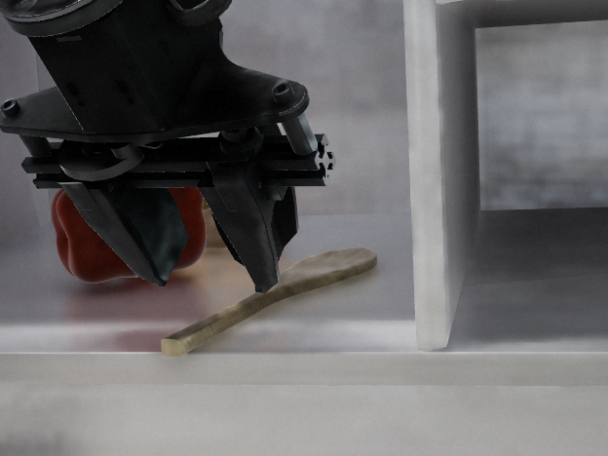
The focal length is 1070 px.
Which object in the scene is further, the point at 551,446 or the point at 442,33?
the point at 551,446

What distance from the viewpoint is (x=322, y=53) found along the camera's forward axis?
57.6 cm

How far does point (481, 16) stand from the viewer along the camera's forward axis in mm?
409

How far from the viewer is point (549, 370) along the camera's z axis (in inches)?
11.91

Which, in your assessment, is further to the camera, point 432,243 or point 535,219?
point 535,219

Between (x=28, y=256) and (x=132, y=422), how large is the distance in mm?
118

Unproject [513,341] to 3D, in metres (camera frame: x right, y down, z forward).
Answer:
(0.061, 0.033, 0.314)

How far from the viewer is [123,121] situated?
290mm

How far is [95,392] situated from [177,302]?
6.8 centimetres

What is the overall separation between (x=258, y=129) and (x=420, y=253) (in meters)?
0.06

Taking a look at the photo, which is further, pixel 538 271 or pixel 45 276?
pixel 45 276

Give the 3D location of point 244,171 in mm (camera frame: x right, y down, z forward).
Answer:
(-16, -15, 291)

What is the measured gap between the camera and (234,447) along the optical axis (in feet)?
1.39

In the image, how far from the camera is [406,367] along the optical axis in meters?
0.31

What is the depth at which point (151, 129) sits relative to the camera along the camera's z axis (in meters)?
0.29

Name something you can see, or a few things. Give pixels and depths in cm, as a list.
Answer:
- wooden spoon [332,272]: 40.4 cm

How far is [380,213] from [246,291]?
0.19m

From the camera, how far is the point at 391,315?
353 millimetres
